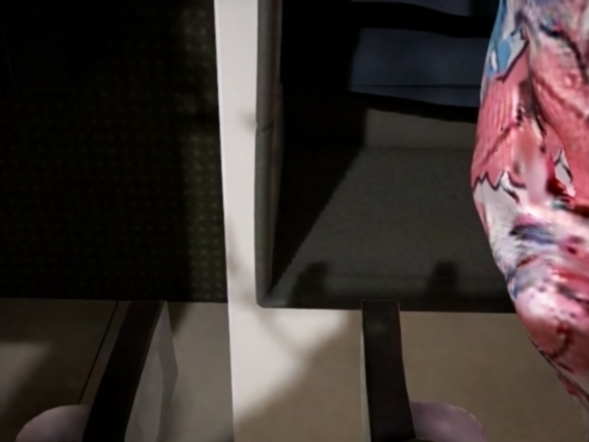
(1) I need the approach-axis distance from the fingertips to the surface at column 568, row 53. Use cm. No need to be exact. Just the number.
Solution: 4
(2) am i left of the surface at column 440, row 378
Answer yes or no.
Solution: yes
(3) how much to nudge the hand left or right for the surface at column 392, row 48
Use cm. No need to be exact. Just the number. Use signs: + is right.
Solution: +4
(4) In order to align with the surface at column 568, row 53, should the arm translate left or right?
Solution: right
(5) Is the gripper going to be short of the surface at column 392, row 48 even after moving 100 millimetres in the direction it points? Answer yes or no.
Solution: yes
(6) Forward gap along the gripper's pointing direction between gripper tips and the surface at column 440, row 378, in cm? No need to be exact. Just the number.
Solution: 22
